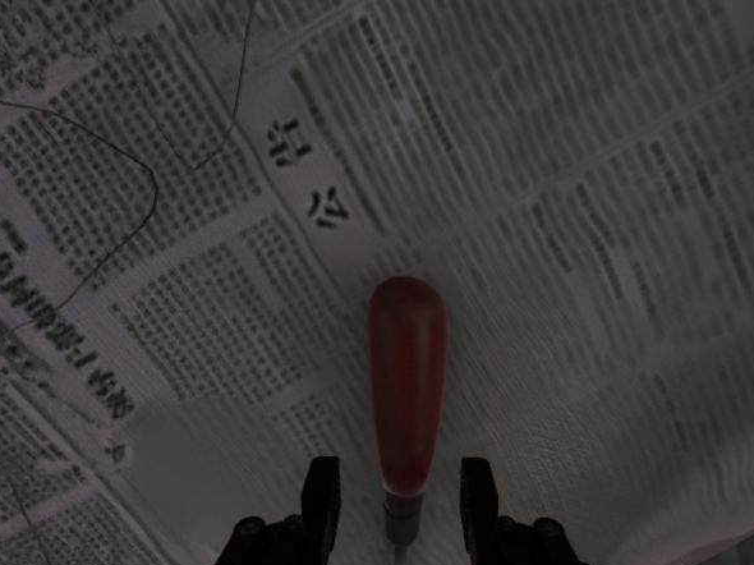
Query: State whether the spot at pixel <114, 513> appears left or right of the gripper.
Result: Left, that's it.
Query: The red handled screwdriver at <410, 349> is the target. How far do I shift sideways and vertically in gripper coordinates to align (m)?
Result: You'd move 0.003 m to the right and 0.042 m up.
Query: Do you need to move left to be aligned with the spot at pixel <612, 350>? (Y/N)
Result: N
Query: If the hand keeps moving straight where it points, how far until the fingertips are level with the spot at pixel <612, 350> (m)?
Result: 0.030 m from the fingertips.
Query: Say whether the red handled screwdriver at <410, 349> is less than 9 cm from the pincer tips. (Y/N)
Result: Y
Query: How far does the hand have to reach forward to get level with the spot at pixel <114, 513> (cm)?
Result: Roughly 3.6 cm.
